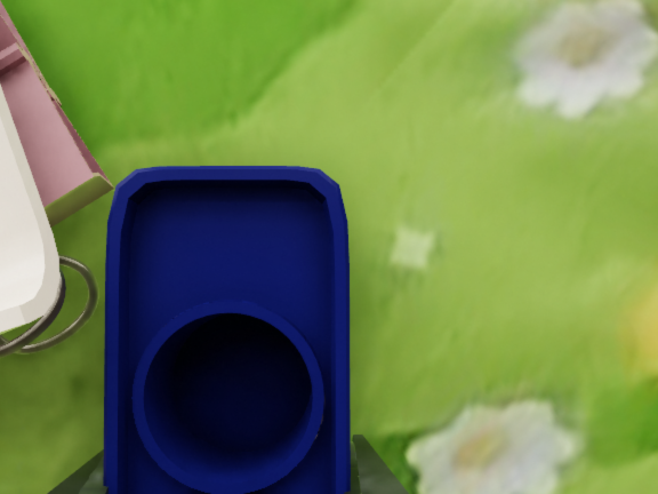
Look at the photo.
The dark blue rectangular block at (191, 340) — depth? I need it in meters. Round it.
0.12 m.
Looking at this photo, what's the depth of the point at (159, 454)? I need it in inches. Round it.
4 in.
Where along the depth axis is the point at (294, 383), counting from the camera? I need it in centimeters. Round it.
12 cm.
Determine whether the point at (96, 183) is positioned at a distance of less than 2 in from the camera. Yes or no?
No.
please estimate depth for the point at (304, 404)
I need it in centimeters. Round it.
12 cm.
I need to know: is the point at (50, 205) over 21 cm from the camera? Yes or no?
No.
